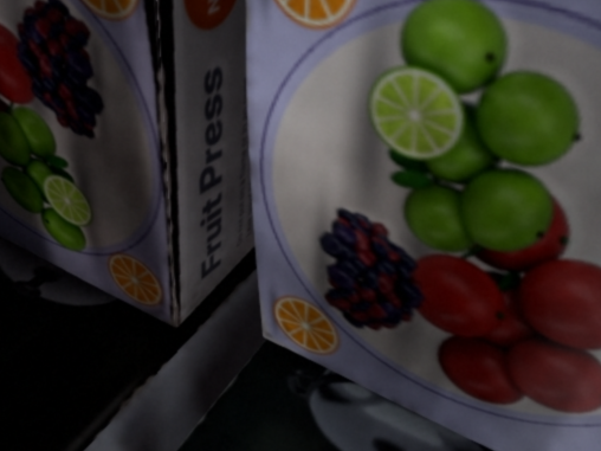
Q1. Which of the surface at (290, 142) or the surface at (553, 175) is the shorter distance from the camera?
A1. The surface at (553, 175)

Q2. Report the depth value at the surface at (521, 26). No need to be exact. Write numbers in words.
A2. Eight centimetres

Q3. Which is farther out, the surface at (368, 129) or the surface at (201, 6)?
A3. The surface at (201, 6)

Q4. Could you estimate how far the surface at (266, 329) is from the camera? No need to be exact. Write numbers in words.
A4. Sixteen centimetres

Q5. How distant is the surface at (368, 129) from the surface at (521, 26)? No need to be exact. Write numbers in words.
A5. Three centimetres

